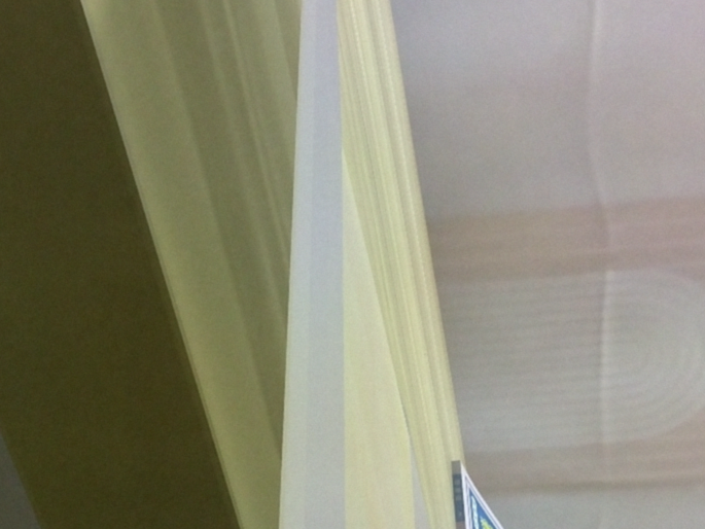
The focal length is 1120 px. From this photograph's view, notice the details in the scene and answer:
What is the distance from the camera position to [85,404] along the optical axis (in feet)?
0.415

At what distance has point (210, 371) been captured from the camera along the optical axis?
13.1 cm

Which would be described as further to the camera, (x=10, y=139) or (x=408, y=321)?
(x=408, y=321)

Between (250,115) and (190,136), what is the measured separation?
42 mm

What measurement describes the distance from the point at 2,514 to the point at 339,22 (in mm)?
209

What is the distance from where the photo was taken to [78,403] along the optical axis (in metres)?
0.126

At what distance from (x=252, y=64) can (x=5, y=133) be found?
0.268ft

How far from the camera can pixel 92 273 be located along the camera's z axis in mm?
118

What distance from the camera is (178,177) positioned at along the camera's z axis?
12.9cm

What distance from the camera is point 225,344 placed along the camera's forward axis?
0.140m

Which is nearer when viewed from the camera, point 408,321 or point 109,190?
point 109,190

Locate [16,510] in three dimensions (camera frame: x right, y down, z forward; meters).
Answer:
(-0.056, 0.041, 0.186)

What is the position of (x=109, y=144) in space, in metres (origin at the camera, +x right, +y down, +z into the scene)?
(-0.024, -0.012, 0.111)

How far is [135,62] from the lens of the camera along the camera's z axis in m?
0.119

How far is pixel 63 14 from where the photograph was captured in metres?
0.105

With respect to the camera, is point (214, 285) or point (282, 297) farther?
point (282, 297)

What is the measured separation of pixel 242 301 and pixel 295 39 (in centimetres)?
10.7
